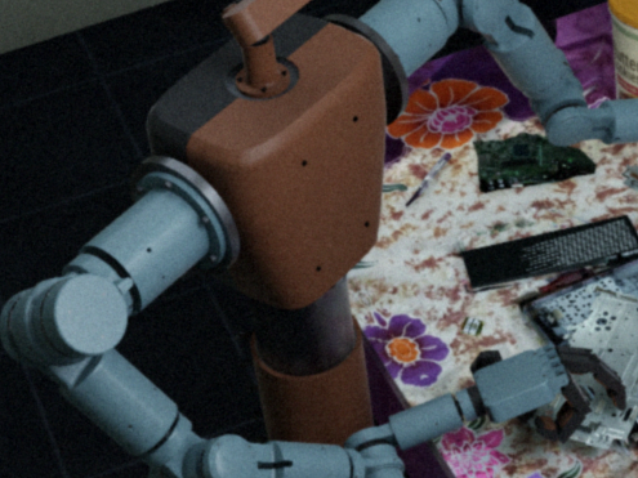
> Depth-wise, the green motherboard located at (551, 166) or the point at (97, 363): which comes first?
point at (97, 363)
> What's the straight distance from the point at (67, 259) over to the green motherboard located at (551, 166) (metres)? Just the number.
1.48
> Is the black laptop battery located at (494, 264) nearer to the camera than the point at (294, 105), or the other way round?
point at (294, 105)
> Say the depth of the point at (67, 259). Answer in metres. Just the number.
4.12
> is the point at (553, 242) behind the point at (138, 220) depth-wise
Yep.
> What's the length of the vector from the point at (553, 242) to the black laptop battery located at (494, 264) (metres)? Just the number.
0.10
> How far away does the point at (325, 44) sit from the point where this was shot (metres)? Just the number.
2.38
